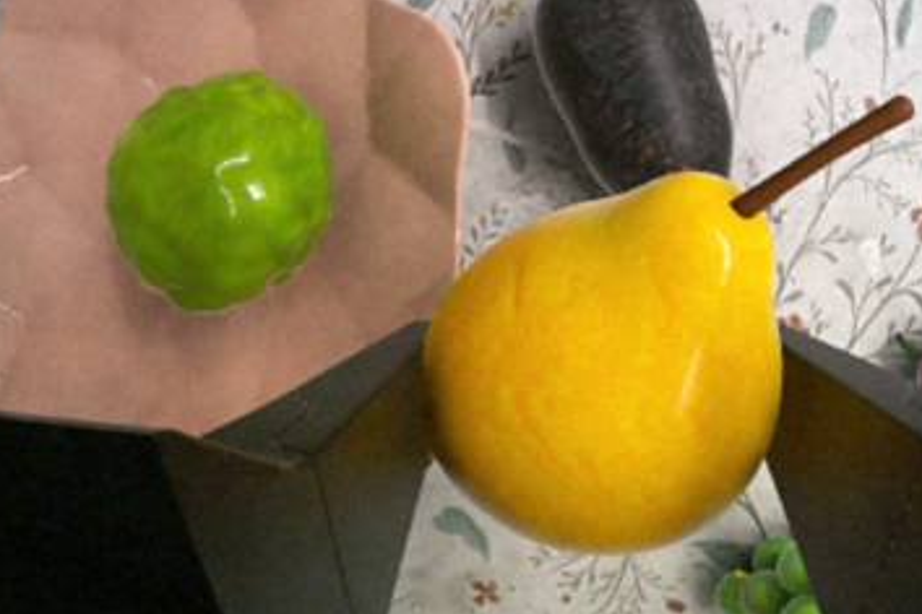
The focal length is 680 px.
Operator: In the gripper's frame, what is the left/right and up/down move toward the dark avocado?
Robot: Translate 2.3 centimetres right and 3.8 centimetres up.
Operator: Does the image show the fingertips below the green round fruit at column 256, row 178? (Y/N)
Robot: Y.
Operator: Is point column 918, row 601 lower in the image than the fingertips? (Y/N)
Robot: Y.
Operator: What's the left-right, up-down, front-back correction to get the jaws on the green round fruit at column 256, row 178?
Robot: 8.4 centimetres left, 1.3 centimetres up and 7.1 centimetres forward from the fingertips.
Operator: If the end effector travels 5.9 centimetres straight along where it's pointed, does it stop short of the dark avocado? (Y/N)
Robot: Y
